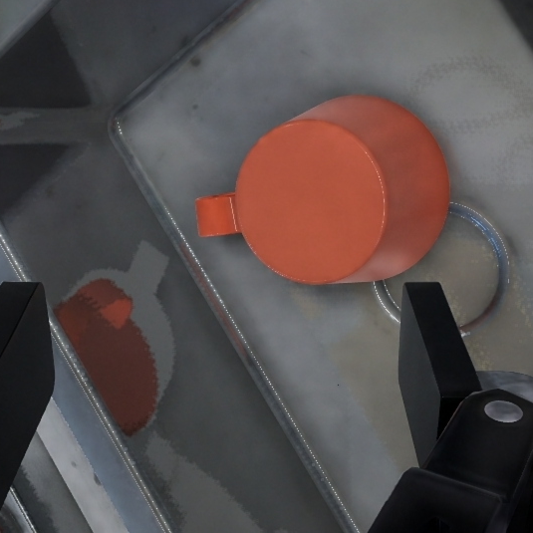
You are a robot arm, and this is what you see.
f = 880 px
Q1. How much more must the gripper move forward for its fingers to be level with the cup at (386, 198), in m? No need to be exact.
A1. roughly 0.07m

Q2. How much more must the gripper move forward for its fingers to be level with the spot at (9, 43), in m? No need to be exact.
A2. roughly 0.09m

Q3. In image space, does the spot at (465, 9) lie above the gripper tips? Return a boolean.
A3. true

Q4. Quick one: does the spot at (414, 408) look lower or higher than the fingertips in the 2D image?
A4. lower

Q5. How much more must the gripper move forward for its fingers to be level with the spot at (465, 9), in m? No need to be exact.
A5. roughly 0.11m

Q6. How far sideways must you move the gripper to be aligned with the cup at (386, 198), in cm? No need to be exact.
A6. right: 4cm

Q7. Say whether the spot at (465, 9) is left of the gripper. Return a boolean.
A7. false

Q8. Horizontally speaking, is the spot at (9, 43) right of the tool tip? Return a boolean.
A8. false

